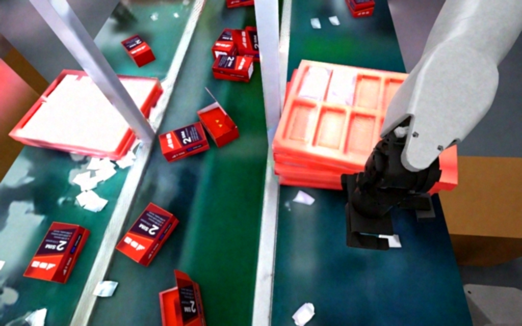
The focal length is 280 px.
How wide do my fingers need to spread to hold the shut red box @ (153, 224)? 95 mm
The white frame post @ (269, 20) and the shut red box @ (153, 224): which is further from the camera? the shut red box
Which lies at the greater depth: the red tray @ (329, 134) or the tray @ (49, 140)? the tray
